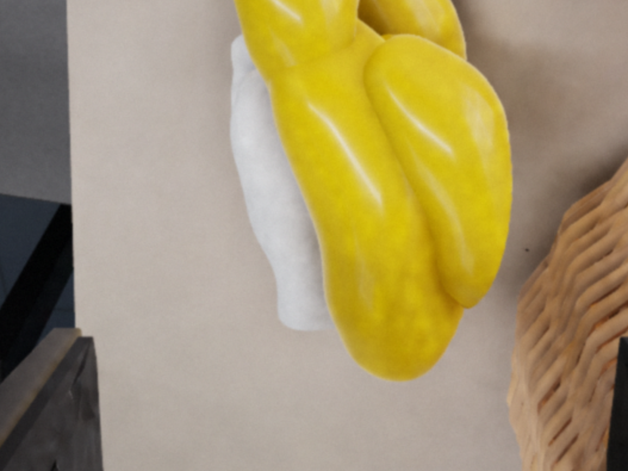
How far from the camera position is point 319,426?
310mm

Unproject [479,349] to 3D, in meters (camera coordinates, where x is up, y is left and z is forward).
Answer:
(-0.036, -0.053, 0.285)

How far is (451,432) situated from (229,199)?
11.5cm

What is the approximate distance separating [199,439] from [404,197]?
0.566ft

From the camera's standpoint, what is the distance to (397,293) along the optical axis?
0.598 ft

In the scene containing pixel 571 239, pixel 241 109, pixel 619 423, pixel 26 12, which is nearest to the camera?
pixel 619 423

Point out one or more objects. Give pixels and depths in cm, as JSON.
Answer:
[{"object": "yellow fruit", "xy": [389, 199], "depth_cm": 17.6}]

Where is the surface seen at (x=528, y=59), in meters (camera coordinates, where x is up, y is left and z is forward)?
(0.045, -0.055, 0.230)

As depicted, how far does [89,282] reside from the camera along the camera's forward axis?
28.2cm

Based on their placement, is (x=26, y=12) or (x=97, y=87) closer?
(x=97, y=87)

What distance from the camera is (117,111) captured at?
0.811 ft

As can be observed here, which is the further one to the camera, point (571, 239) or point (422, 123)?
point (571, 239)

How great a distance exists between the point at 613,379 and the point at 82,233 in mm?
161

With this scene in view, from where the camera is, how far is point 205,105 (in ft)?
0.801

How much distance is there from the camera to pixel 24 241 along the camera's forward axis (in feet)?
4.138

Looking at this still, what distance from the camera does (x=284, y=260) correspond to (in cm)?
20.6

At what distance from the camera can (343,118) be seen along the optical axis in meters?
0.176

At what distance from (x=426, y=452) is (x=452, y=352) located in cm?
4.7
